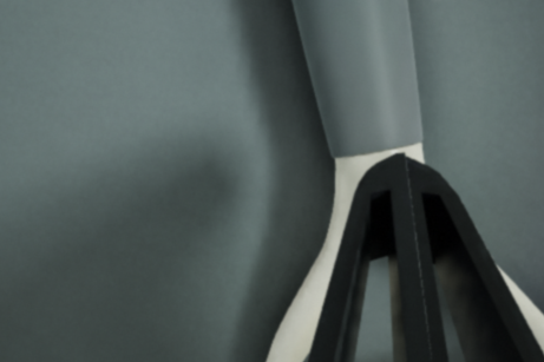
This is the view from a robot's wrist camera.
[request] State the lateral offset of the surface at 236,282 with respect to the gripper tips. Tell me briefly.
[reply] 3.1 centimetres left to line up with the surface at 236,282.
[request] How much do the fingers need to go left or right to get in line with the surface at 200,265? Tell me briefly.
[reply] Close to 3.8 centimetres left.
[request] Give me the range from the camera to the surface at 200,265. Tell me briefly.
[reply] About 16.4 centimetres.
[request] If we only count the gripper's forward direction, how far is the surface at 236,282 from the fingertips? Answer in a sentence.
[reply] That'd be 2.7 centimetres.
